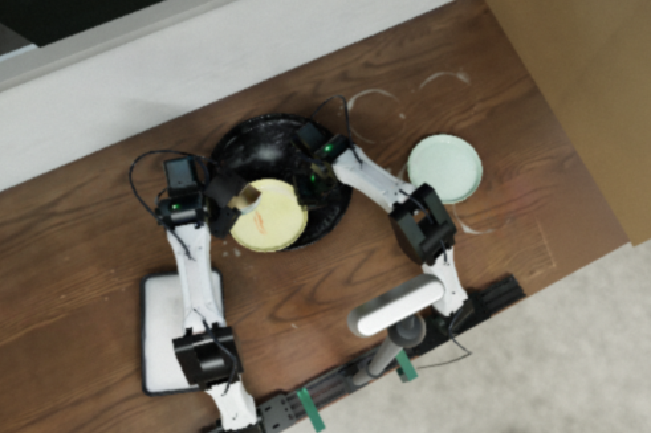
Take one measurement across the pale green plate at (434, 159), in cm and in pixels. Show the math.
Real size ≈ 18.5 cm
Edges: (415, 148), (478, 186)
Size in pixels = sqrt((478 - 415)^2 + (186 - 148)^2) = 74 px
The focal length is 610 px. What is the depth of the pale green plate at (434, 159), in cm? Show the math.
Depth = focal length * real size / size in pixels = 610 * 18.5 / 74 = 152.5 cm
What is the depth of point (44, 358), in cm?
134.1
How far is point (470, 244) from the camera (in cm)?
148.2
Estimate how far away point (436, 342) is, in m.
1.371
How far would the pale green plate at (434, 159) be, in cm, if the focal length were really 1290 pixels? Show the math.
Depth = focal length * real size / size in pixels = 1290 * 18.5 / 74 = 322.5 cm
